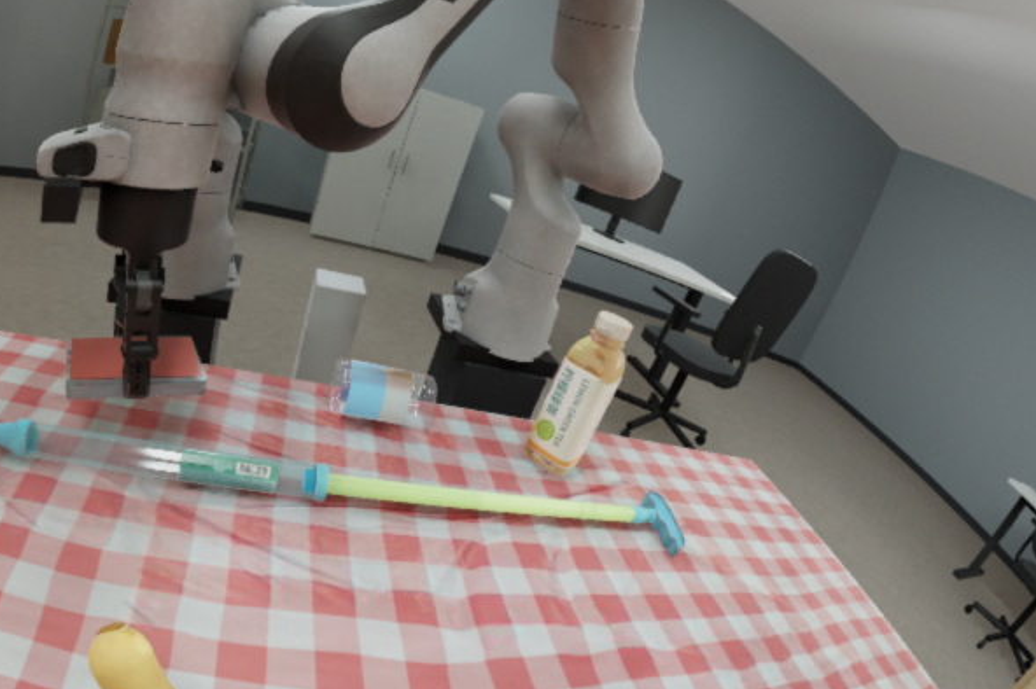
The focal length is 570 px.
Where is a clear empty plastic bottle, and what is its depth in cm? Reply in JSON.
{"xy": [403, 401], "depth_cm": 59.4}
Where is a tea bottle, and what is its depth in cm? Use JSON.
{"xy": [564, 417], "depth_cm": 61.7}
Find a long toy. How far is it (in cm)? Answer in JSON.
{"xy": [238, 473], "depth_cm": 43.9}
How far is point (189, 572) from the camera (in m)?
0.367
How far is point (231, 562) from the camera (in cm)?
39.0
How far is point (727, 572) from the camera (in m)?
0.592
